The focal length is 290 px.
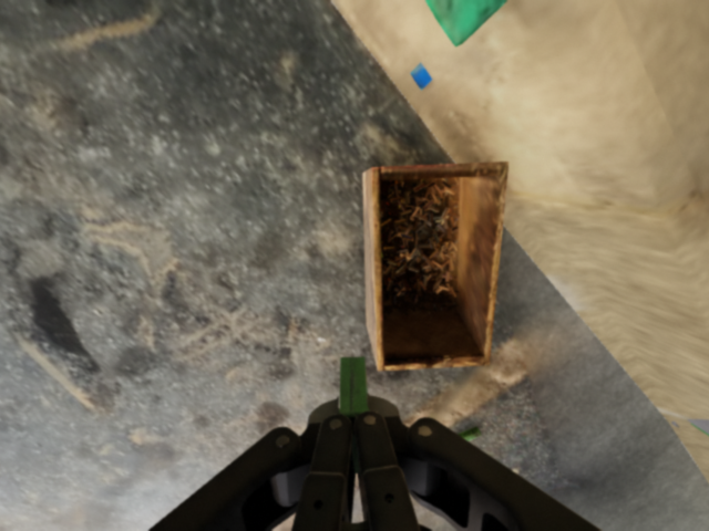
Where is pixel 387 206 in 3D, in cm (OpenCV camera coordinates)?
(3.4, -6.1, 29.9)

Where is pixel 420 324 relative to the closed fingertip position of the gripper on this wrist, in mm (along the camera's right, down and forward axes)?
(75, 8, 172)

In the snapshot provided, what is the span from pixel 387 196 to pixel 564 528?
258mm

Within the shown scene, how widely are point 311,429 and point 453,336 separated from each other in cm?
22.7

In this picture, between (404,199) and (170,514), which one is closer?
(170,514)

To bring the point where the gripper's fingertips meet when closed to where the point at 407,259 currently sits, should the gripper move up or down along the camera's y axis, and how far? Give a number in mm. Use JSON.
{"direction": "up", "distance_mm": 64}

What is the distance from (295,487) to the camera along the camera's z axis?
10.0cm

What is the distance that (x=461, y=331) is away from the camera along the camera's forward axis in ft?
1.021

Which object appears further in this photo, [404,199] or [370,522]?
[404,199]

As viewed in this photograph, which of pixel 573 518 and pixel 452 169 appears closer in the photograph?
pixel 573 518

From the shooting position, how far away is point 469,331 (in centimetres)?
31.0

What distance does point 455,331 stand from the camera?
12.27 inches

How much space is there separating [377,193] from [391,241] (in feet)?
0.291

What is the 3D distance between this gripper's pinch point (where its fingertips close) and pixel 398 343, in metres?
0.151

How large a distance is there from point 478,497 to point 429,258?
241 millimetres

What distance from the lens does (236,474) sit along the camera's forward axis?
0.091 m

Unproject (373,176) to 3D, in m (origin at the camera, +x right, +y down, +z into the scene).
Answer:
(0.015, -0.067, 0.220)

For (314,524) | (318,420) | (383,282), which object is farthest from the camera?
(383,282)

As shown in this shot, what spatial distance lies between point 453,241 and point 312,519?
28.0 cm

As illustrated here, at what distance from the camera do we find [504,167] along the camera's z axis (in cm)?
22.4

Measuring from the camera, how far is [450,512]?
0.097 metres

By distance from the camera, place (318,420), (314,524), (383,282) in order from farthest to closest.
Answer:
(383,282) > (318,420) > (314,524)

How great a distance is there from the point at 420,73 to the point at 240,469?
1.042 feet

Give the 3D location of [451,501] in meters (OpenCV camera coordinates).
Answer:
(0.034, 0.081, 0.100)

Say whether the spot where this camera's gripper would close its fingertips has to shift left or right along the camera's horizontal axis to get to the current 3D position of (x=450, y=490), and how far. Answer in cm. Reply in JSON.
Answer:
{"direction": "right", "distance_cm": 3.5}

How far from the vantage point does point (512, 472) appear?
8.6 cm

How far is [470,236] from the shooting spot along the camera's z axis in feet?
0.952
